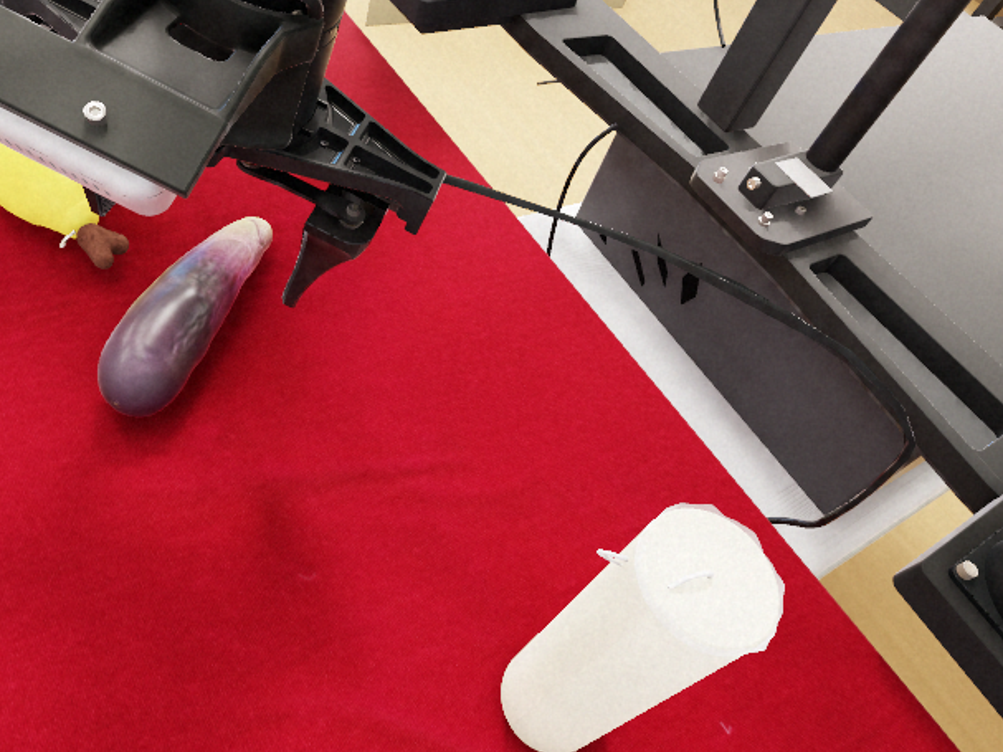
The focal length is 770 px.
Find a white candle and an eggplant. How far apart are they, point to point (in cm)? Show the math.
White candle: at (610, 642), depth ≈ 26.2 cm
Eggplant: at (172, 318), depth ≈ 38.1 cm
Gap in the image plane ≈ 22.8 cm
Depth gap = 38.1 - 26.2 = 11.9 cm
Distance = √(gap in the image plane² + depth gap²) = √(22.8² + 11.9²) = 25.7 cm
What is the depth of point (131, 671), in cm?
32.6
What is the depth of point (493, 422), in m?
0.45
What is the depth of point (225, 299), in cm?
41.3
